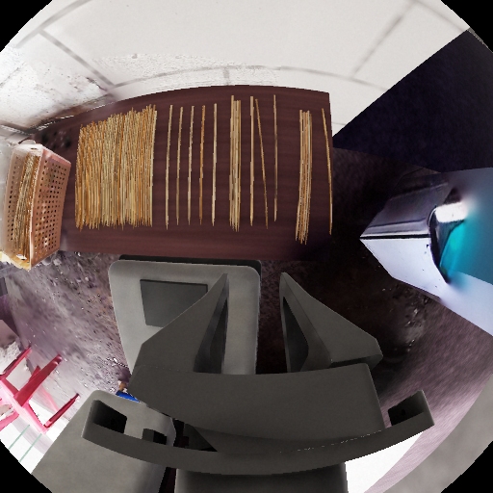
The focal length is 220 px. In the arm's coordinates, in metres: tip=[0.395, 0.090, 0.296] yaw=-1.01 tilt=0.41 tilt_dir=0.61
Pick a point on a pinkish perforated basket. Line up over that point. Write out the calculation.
Pinkish perforated basket: at (44, 155)
Spot straight below the gripper: (252, 234)
Gap right in the picture ≈ -0.389 m
Gap up in the picture ≈ 0.167 m
Picture right, in the arm's axes = (cos(yaw), sin(yaw)) = (cos(-1.01), sin(-1.01)) = (0.532, -0.847)
Picture up, in the arm's axes = (-sin(yaw), cos(yaw)) = (0.847, 0.532)
Move = gap right × picture right + gap up × picture up = -0.389 × (0.532, -0.847) + 0.167 × (0.847, 0.532) = (-0.065, 0.418) m
Target = tip + move = (0.395, 0.090) + (-0.065, 0.418) = (0.330, 0.508) m
Distance to move = √((-0.065)² + 0.418²) = 0.423 m
Lined up to begin with (within 0.02 m)? 0.423 ≥ 0.02, so no
